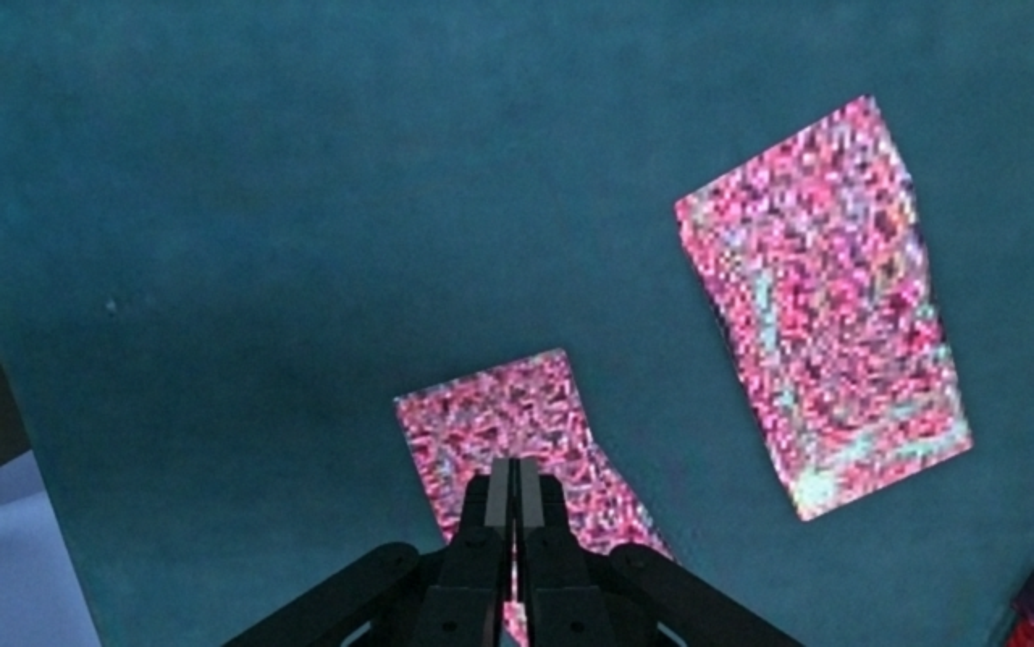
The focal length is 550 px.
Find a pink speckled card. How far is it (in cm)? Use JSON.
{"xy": [441, 444], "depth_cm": 26.7}
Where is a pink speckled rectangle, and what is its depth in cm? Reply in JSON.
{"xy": [819, 346], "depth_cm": 25.5}
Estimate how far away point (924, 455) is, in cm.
27.0
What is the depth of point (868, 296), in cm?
24.9
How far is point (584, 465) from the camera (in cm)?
27.1
